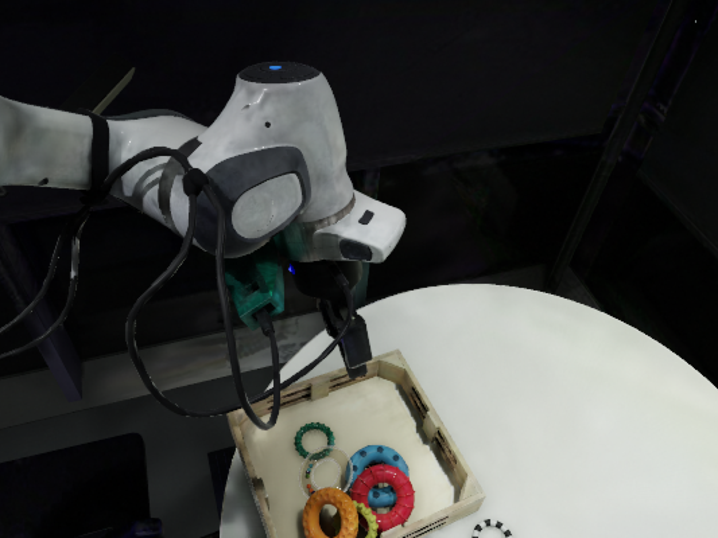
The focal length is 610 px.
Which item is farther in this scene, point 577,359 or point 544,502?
point 577,359

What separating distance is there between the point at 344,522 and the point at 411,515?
0.123 m

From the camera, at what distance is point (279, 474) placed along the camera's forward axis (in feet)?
3.081

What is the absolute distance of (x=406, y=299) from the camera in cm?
120.4

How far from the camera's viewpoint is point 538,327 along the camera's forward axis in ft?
3.861

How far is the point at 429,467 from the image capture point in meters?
0.962

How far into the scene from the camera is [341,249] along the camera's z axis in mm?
578

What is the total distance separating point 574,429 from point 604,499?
122 millimetres

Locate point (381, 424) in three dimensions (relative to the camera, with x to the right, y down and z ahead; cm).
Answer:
(3.8, 25.6, 100.8)

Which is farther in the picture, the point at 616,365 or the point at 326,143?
the point at 616,365

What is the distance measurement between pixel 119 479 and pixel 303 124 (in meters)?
0.696

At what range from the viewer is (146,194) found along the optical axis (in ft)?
1.709

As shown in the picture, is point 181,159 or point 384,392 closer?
point 181,159

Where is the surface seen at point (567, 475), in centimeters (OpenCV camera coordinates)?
(33.4, 33.1, 96.9)

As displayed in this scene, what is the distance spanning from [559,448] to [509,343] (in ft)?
0.713

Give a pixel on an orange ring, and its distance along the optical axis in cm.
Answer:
[346,505], 84.3 cm

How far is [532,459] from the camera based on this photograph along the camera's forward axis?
98.5 centimetres

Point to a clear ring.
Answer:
(337, 456)

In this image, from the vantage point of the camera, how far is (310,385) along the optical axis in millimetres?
999

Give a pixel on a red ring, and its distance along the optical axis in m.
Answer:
(380, 475), 0.881 m

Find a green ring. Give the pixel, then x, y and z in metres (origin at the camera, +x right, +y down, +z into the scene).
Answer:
(326, 431), at (-0.051, 0.260, 0.983)
